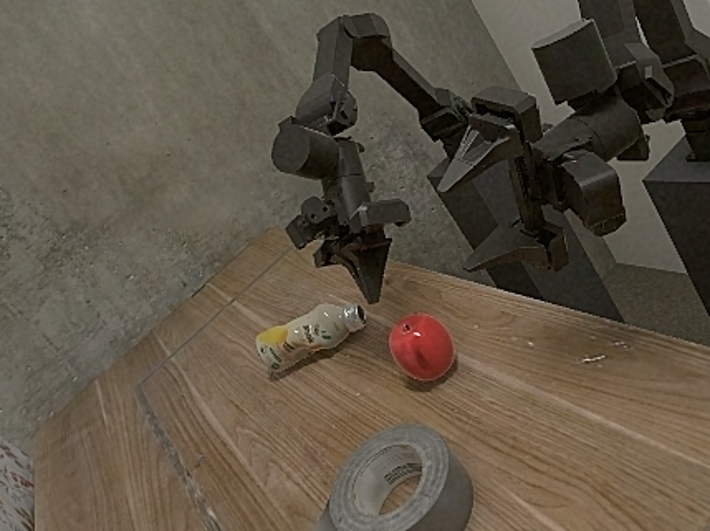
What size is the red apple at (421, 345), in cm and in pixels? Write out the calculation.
Actual span: about 7.8 cm
Edge pixels: (407, 317), (437, 377)
Span in pixels = sqrt((437 - 407)^2 + (377 - 317)^2) = 67 px
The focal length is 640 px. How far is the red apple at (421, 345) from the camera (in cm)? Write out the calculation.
Distance from the camera = focal length * actual span / span in pixels = 640 * 7.8 / 67 = 74.5 cm
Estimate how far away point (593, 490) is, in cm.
53.2
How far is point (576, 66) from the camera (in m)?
0.568
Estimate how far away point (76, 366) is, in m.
1.485
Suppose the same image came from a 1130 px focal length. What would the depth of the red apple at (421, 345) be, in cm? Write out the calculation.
Distance from the camera = focal length * actual span / span in pixels = 1130 * 7.8 / 67 = 131.6 cm
